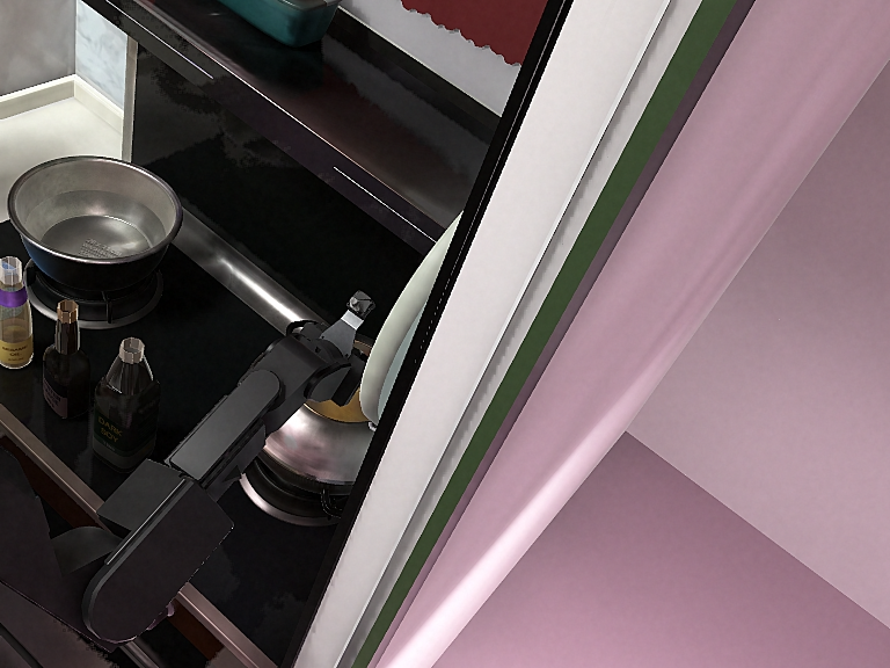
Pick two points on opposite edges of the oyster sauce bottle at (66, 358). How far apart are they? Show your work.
Real span ≈ 6.2 cm
Endpoints: (43, 358), (89, 358)
Apparent span = 89 - 43 = 46 px
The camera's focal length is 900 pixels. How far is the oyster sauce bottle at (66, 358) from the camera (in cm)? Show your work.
Distance = focal length × real span / apparent span = 900 × 6.2 / 46 = 121.3 cm
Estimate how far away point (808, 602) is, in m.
2.54
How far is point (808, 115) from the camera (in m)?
1.14
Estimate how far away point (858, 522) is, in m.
2.46
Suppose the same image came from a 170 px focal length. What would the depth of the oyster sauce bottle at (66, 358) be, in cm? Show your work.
Distance = focal length × real span / apparent span = 170 × 6.2 / 46 = 22.9 cm
